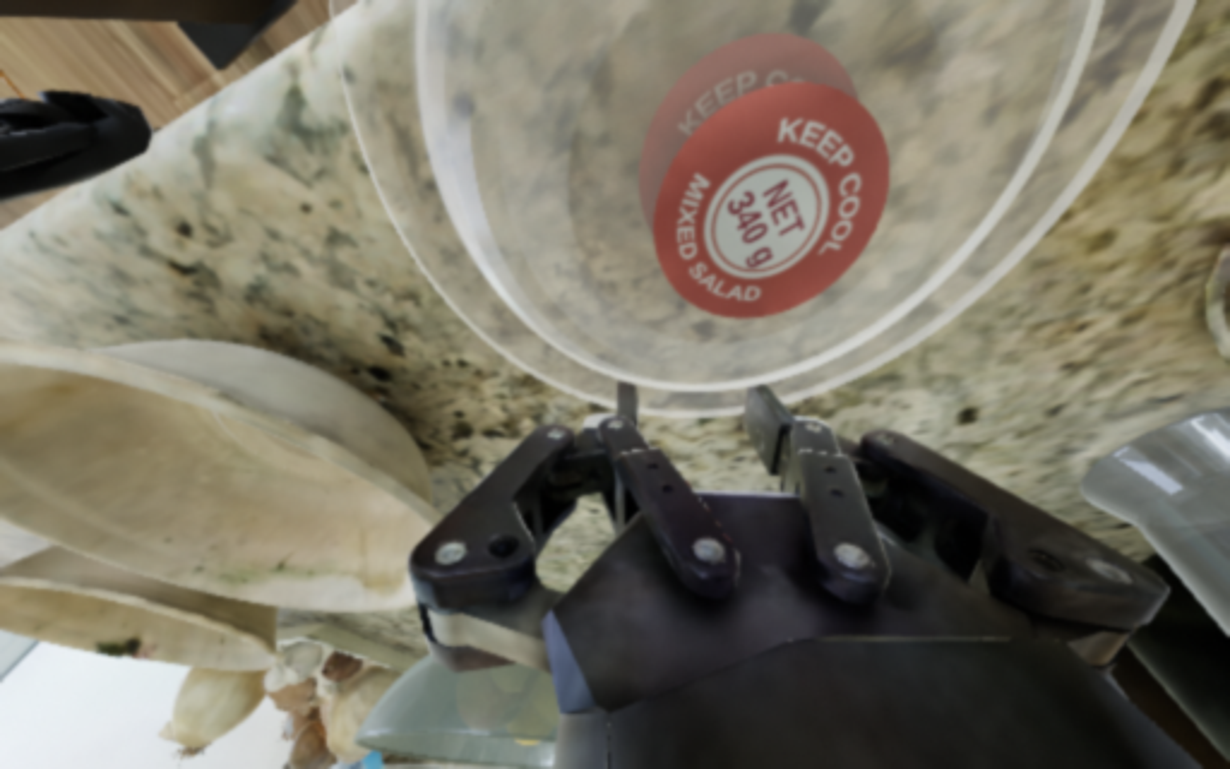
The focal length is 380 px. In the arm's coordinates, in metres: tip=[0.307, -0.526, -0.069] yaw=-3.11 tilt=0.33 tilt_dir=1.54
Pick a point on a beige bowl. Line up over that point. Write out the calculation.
Beige bowl: at (251, 462)
Spot straight below the gripper: (687, 393)
Error right in the picture ≈ -0.256 m
Error up in the picture ≈ -0.072 m
Picture right, in the arm's axes = (cos(yaw), sin(yaw)) = (cos(-3.11), sin(-3.11)) = (-1.000, -0.032)
Picture up, in the arm's axes = (-sin(yaw), cos(yaw)) = (0.032, -1.000)
Move = error right × picture right + error up × picture up = -0.256 × (-1.000, -0.032) + (-0.072) × (0.032, -1.000) = (0.254, 0.080) m
Goal = tip + move = (0.307, -0.526) + (0.254, 0.080) = (0.561, -0.446) m
Distance to move = √(0.254² + 0.080²) = 0.266 m
Lined up before the move (within 0.02 m)? 0.266 ≥ 0.02, so no
